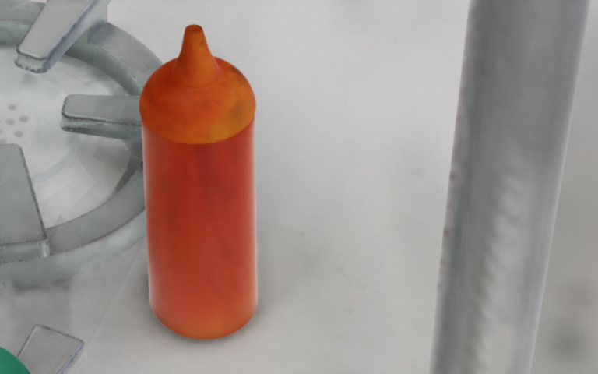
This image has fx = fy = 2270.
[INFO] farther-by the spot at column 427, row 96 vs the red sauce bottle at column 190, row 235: 0.12 meters.
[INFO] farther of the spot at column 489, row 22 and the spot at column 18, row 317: The spot at column 18, row 317.
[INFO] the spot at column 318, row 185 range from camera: 0.78 meters.
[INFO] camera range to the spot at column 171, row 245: 0.70 meters.
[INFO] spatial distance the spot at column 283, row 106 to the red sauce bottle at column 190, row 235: 0.12 meters.
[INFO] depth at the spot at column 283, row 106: 0.81 meters.
